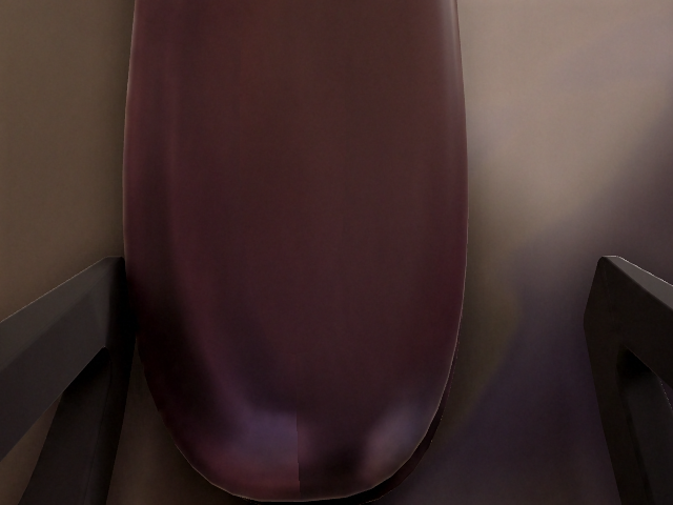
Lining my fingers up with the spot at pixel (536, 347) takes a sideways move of 32 millimetres to the right.
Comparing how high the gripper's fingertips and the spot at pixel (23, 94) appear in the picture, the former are lower.
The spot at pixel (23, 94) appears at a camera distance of 150 millimetres.
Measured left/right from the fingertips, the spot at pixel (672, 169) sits 61 millimetres to the right.
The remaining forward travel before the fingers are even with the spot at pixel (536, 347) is 5 millimetres.
